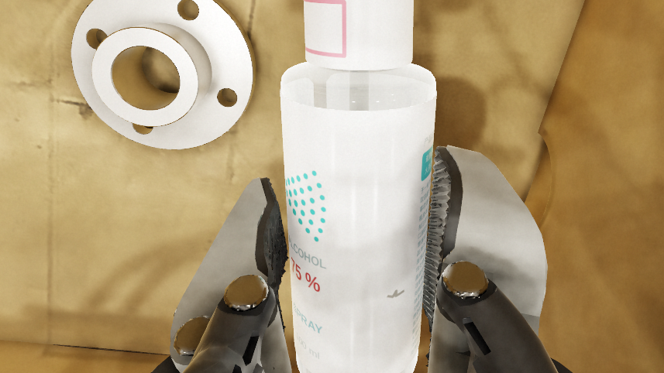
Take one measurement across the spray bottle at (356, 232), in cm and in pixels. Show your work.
True size: about 3.7 cm
Edge pixels: (288, 232), (426, 234)
Size in pixels = sqrt((426 - 288)^2 + (234 - 232)^2) = 138 px
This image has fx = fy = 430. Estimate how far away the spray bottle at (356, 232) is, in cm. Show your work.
Depth = focal length * true size / size in pixels = 430 * 3.7 / 138 = 11.5 cm
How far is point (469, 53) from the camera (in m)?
0.159
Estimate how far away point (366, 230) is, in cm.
10.4
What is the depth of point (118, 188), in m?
0.161
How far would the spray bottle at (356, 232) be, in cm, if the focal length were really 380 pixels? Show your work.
Depth = focal length * true size / size in pixels = 380 * 3.7 / 138 = 10.2 cm
